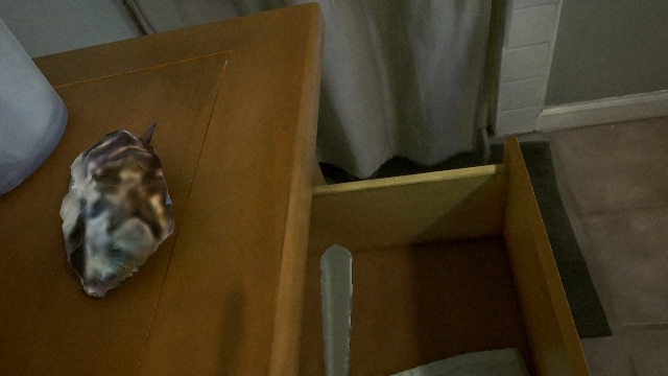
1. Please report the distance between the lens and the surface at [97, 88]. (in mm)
466 mm
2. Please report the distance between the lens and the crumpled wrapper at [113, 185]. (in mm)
305 mm
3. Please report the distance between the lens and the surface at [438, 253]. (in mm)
538 mm
